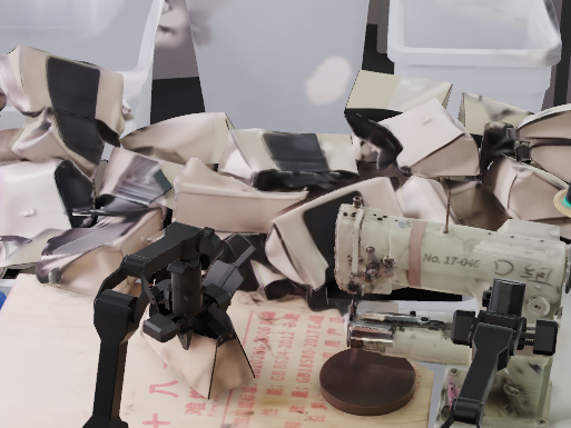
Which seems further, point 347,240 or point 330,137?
point 330,137

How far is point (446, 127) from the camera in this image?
388.7 cm

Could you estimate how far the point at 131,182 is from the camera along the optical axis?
155.37 inches

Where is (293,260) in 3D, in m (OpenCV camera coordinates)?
(0.016, 0.099, 3.670)

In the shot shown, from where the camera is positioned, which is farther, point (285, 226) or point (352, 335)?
point (285, 226)

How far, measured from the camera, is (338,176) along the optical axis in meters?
3.879

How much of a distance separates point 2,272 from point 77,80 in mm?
521

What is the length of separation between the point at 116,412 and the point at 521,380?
2.566 feet

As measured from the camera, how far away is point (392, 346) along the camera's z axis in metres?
3.381

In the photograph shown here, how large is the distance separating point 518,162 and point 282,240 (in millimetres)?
590

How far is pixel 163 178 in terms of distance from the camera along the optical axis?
12.924ft

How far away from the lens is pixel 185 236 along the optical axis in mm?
3235

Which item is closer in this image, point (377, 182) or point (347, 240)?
point (347, 240)

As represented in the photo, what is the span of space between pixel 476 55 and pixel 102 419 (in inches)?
83.32

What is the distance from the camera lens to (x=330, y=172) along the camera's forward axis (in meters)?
3.889

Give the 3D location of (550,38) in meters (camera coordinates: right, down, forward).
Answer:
(0.760, -0.505, 4.964)

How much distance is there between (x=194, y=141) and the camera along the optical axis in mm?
4137

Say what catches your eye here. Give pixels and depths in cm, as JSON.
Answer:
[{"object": "beige sewing machine", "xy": [539, 249], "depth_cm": 320.7}, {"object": "pale boxy pouch", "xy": [421, 138], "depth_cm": 390.1}]
